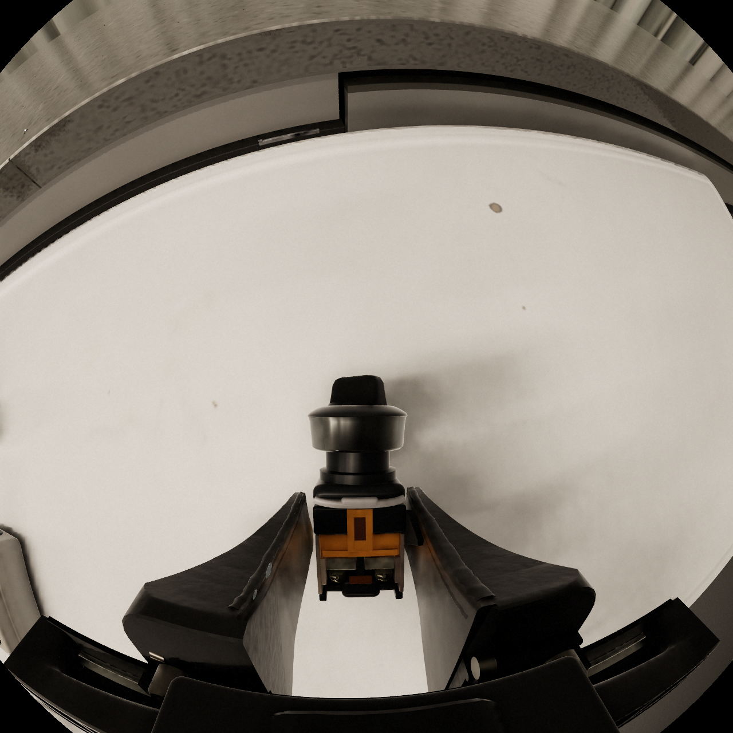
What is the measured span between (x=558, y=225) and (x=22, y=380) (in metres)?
0.409

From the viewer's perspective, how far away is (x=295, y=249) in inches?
6.61

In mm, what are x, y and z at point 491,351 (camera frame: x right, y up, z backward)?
(65, 8, -161)

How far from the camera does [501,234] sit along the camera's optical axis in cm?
17.6

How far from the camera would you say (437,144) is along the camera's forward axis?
0.189 m

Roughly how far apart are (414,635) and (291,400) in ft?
0.473

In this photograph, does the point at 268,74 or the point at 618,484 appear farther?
the point at 618,484

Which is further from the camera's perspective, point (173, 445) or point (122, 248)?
point (122, 248)

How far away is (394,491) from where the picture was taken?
9.1 cm

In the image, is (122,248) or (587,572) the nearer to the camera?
(587,572)

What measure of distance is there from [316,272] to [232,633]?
0.525 feet

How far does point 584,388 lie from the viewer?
0.160 metres

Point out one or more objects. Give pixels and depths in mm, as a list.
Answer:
- black rotary knob switch [370,522]: 88 mm

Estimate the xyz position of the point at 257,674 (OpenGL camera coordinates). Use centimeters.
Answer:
(-1.6, -4.7, -3.1)

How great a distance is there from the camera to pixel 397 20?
9.8 centimetres

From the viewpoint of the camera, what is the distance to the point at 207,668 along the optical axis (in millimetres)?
31

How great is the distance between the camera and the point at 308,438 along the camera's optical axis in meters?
0.150

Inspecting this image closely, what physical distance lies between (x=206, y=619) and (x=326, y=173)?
0.711 feet
